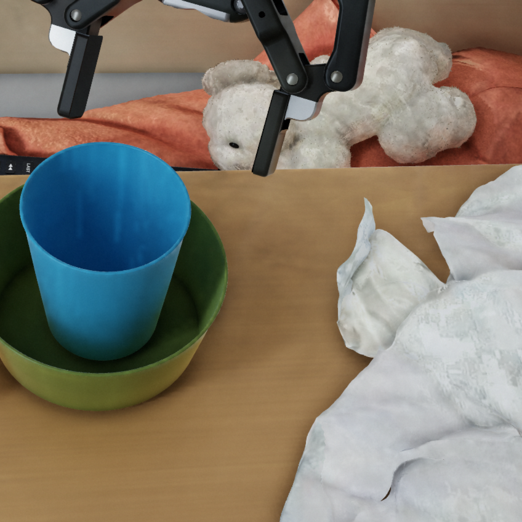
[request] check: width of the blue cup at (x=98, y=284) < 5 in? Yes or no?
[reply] Yes.
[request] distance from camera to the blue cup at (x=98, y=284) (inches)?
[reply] 24.9 in.
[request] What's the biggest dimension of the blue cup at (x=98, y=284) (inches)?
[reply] 4.0 in.
